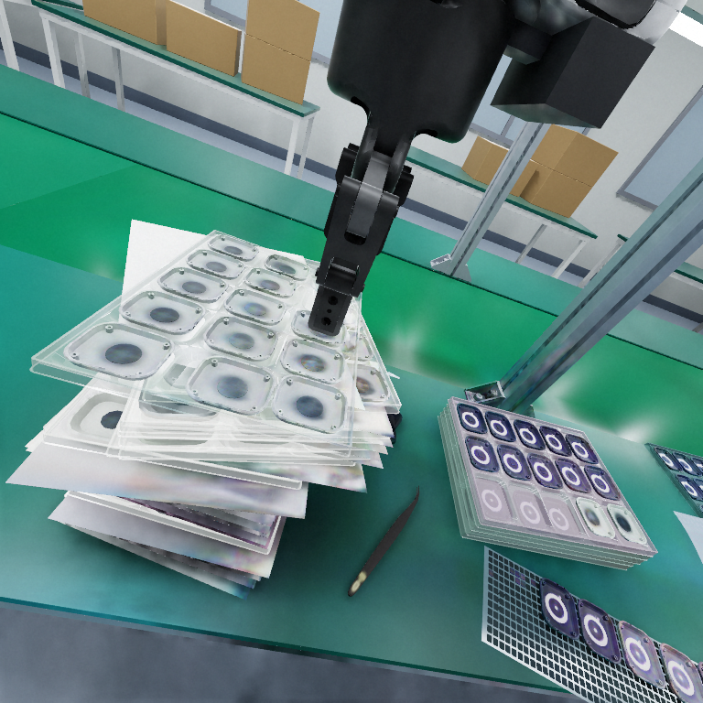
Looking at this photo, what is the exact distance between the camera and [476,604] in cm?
30.4

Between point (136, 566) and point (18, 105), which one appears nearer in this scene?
point (136, 566)

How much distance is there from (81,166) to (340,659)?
935 mm

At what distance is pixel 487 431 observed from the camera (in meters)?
0.411

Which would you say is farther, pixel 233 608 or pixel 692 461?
pixel 692 461

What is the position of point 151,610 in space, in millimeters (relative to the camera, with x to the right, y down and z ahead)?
(-141, 182, 231)

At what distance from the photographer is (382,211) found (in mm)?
135

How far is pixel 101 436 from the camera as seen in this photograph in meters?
0.198

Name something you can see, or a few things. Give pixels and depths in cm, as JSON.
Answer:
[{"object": "clear tray", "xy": [457, 503], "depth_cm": 37.0}, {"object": "grey metal post", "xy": [585, 324], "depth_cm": 39.9}, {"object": "whitish rounded-square housing", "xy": [229, 394], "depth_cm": 17.1}, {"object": "black tweezers", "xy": [393, 535], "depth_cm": 32.0}]

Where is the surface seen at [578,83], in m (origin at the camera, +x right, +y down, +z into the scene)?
(0.084, -0.099, 0.122)

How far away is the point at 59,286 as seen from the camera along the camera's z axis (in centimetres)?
41.7

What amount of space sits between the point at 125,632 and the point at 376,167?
103.3 centimetres

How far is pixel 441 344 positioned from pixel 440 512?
0.339 metres

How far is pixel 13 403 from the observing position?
300mm

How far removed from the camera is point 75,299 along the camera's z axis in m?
0.411

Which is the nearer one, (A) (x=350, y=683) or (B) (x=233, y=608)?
(B) (x=233, y=608)

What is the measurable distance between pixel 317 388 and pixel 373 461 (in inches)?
3.08

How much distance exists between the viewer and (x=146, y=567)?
9.70 inches
